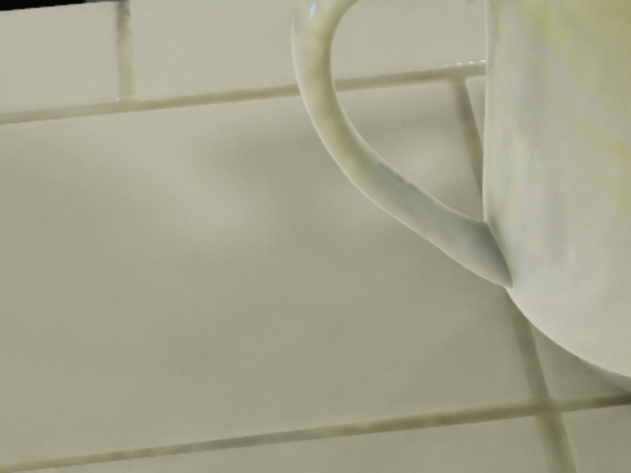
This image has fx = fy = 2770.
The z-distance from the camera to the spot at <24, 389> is 516 millimeters.
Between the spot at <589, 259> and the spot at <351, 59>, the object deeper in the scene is the spot at <351, 59>.
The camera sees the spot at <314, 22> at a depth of 459 millimeters.
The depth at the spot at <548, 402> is 506 millimeters.
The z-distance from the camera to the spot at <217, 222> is 554 millimeters.
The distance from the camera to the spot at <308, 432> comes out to 503 millimeters.
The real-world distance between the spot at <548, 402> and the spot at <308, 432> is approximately 44 millimeters.
